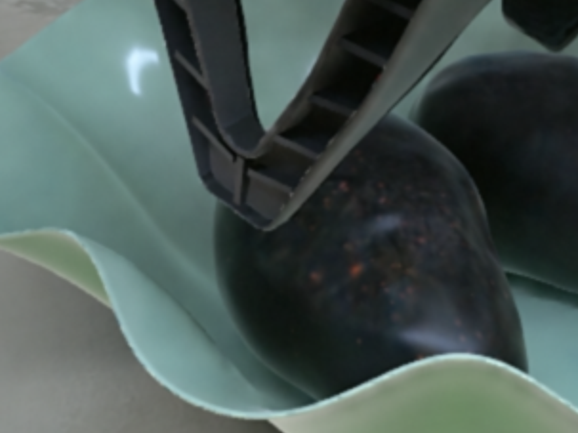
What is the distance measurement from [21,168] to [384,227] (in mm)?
78

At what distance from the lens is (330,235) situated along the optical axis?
261 mm

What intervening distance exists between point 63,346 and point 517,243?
112 millimetres

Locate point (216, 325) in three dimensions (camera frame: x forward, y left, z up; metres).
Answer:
(0.312, 0.017, -0.026)

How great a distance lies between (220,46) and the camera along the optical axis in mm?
178

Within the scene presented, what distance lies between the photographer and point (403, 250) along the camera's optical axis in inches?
10.11

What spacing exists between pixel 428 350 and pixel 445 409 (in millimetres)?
19

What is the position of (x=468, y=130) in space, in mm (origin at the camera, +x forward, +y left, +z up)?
(316, -43, 21)

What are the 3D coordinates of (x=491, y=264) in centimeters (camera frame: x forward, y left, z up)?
(26.4, -4.1, -1.0)

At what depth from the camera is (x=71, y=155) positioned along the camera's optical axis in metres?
0.292

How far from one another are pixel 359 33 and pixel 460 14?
1.3 centimetres

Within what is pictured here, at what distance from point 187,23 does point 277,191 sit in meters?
0.026

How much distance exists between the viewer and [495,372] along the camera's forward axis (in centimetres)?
20.8

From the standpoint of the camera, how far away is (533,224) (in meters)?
0.309

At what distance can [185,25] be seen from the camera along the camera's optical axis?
18.3 centimetres

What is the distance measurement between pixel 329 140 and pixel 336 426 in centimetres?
7.0

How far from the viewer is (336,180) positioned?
26.6 cm

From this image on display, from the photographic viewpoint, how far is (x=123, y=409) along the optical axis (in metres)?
0.302
